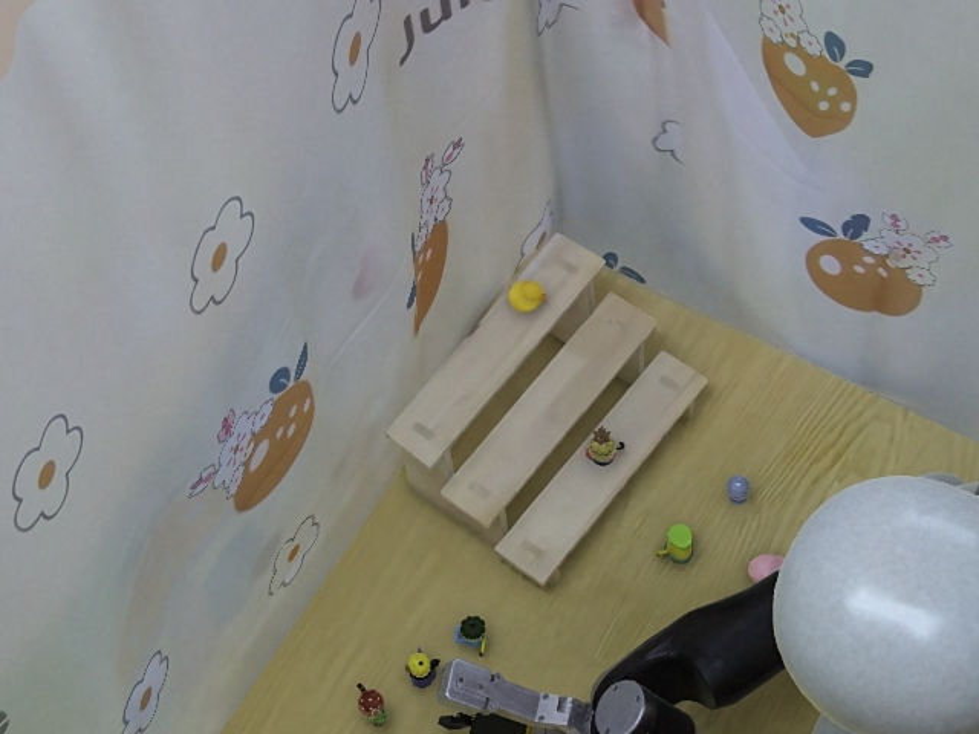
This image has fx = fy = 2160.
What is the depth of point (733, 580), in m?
2.276
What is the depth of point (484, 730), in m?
2.108
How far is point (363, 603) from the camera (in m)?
2.298
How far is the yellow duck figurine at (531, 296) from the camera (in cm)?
227.1
